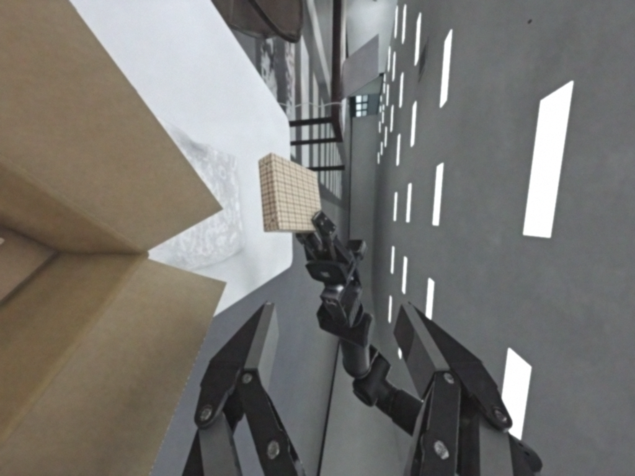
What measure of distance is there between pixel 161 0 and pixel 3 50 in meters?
0.332

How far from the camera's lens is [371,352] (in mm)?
583

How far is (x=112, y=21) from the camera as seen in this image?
0.212m

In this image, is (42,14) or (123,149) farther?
(123,149)

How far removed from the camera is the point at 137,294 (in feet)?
0.453

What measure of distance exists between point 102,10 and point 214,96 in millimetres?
166

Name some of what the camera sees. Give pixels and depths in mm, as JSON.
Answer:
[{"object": "beige plaid box", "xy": [297, 210], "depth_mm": 275}]

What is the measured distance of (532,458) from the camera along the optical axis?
364 mm

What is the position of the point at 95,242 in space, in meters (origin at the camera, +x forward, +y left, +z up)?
(0.143, 0.168, -0.003)

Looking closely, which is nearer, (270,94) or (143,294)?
(143,294)

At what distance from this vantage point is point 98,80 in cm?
9.3

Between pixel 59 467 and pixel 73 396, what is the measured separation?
0.096ft

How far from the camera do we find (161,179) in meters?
0.130

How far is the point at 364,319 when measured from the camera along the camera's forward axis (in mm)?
431

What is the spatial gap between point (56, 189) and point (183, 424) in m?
1.819

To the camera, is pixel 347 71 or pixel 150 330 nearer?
pixel 150 330

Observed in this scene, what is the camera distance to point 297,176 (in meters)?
0.286

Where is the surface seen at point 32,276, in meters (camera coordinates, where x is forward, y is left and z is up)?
(0.157, 0.238, -0.032)
